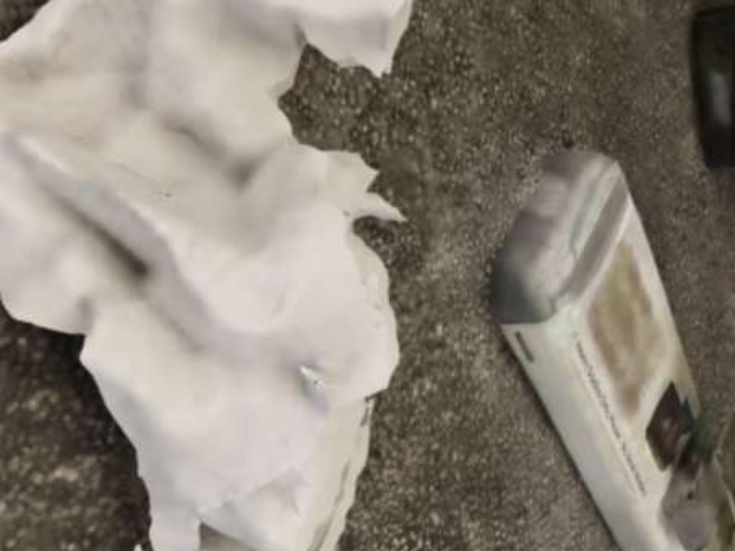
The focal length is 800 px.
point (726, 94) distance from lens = 41.7 cm.
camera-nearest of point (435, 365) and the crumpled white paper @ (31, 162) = The crumpled white paper @ (31, 162).
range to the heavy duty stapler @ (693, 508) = 34.9 cm.
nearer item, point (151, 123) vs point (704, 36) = Point (151, 123).
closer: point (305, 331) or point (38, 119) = Point (305, 331).
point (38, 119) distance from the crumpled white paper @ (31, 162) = 1.7 cm.
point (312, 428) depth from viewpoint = 13.0 cm.
